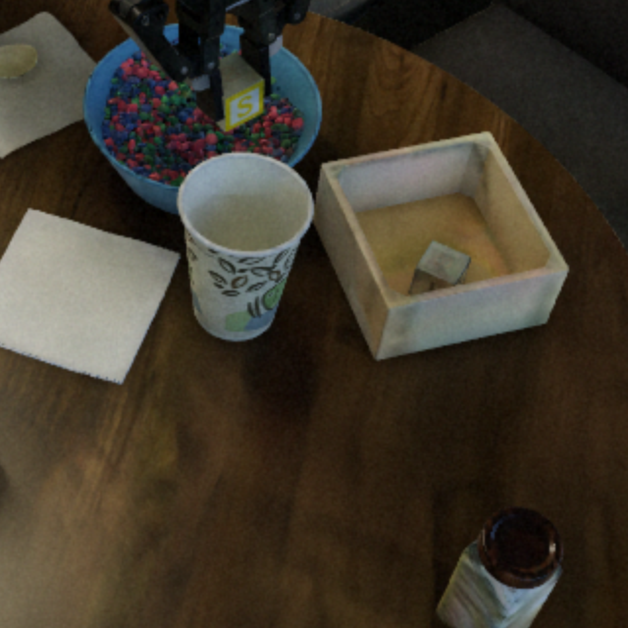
**Question:** Which is nearer to us in this shot, the spice jar at column 473, row 607 or the white patterned paper cup at column 226, row 203?
A: the white patterned paper cup
B: the spice jar
**Answer:** B

**Question:** Now determine: the block at column 240, row 101 or the pale wooden box at column 517, row 258, which is farther from the camera?
A: the pale wooden box
B: the block
**Answer:** A

**Question:** depth from camera for point column 330, row 226
A: 1.680 m
B: 0.963 m
**Answer:** B

**Question:** For this image, determine the depth of point column 348, row 548.
A: 0.848 m
B: 1.789 m
**Answer:** A

**Question:** Point column 381, row 581 and the blue bowl at column 104, row 73: which of them is farther from the lens?
A: the blue bowl at column 104, row 73
B: point column 381, row 581
**Answer:** A

**Question:** Looking at this photo, would you say point column 454, row 134 is nearer to the camera than point column 177, row 615?
A: No
B: Yes
**Answer:** A

**Question:** Determine whether point column 489, row 36 or point column 574, row 432 is closer to the camera.
A: point column 489, row 36
B: point column 574, row 432
**Answer:** B

**Question:** How far is it from the pale wooden box at column 517, row 258 over to the block at column 240, row 101?
A: 0.490 m
B: 0.090 m
C: 0.158 m
D: 0.278 m
**Answer:** D

